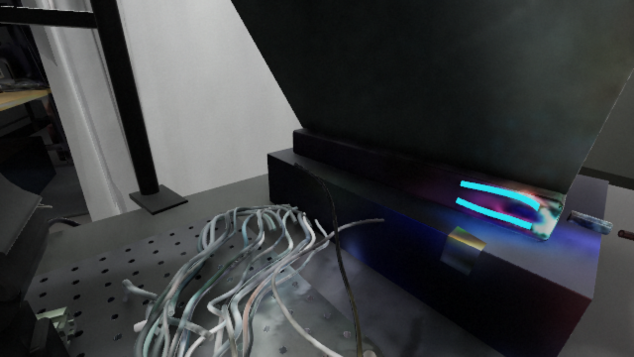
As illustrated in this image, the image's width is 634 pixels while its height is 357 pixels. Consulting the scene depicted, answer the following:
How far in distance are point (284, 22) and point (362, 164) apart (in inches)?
7.32

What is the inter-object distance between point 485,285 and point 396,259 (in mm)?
88

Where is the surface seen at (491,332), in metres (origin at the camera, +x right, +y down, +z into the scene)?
(0.157, 0.138, 0.234)

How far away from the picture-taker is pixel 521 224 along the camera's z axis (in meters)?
0.233

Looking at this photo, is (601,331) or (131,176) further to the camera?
(131,176)

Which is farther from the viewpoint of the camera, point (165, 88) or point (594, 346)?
point (165, 88)

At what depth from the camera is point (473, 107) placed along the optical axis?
0.218 meters

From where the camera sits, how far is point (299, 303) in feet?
0.853

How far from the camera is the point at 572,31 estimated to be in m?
0.145

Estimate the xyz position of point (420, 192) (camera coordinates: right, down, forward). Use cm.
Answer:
(11.8, 1.6, 29.7)

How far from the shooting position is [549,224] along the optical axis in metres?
0.222

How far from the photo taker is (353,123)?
0.342 meters

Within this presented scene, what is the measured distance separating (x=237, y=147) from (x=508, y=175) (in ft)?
5.662

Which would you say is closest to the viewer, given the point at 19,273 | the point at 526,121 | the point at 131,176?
the point at 19,273

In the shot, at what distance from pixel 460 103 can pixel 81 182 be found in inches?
79.93

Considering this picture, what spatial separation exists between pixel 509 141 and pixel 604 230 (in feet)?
0.321

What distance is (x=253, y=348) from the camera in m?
0.219

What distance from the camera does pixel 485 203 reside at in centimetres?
25.2

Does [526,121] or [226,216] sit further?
[226,216]

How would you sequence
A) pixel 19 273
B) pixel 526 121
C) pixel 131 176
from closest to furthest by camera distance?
pixel 19 273, pixel 526 121, pixel 131 176

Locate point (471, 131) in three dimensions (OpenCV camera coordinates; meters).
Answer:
(0.140, -0.043, 0.238)

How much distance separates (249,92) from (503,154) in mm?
1695

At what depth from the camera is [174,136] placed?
1.605 metres
